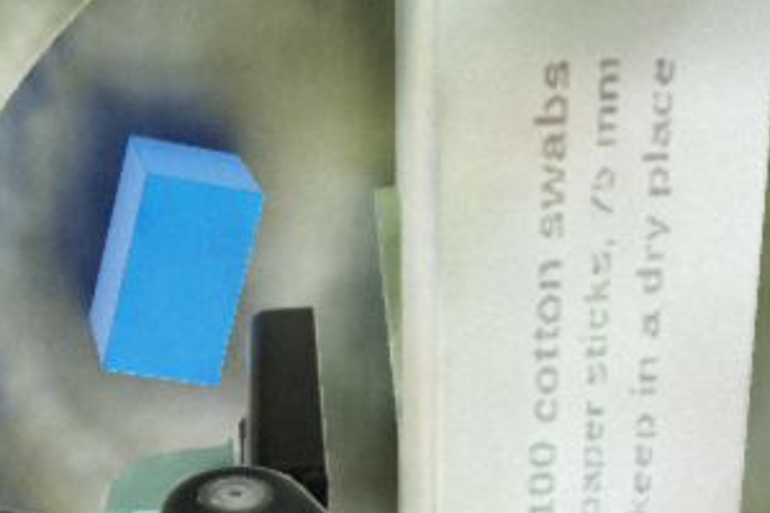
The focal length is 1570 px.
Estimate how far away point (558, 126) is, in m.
0.171
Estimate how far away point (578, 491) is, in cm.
18.7
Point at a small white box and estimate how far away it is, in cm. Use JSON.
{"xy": [591, 483], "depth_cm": 18.6}
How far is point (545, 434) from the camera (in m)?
0.184
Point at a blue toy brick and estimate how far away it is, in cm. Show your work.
Pixel: (150, 260)
Edges: (149, 376), (200, 149)
Span in pixels = sqrt((200 - 149)**2 + (376 - 149)**2) = 233 px
Physical span ~ 3.2 cm
Depth = focal length * physical span / span in pixels = 1570 * 3.2 / 233 = 21.6 cm
